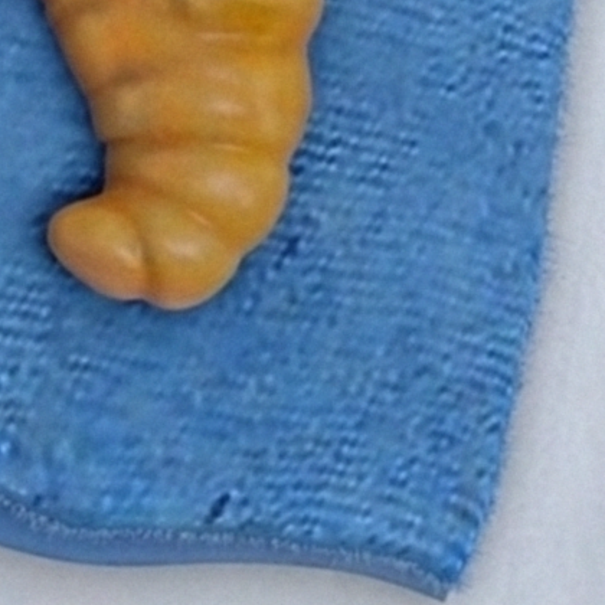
how far between the spot at pixel 324,285 and the croissant near 167,16
A) 2.9 centimetres B) 4.1 centimetres
Answer: B)
Find the distance between the croissant near 167,16 and the camera.
A) 35.3 centimetres B) 66.7 centimetres C) 18.7 centimetres
Answer: B)
Judge whether the blue towel near 332,412 lies more than 120 centimetres away from the camera.
A) Yes B) No
Answer: B)
What depth would a depth sensor at the camera report for the spot at pixel 5,213?
A) 67.8 centimetres B) 44.5 centimetres C) 29.2 centimetres
Answer: A)
what's the real distance the blue towel near 332,412 to the spot at pixel 316,538
(Unit: centimetres)
Answer: 1.5 centimetres.
The spot at pixel 324,285 is less than 100 centimetres from camera, true?
A) No B) Yes
Answer: B)
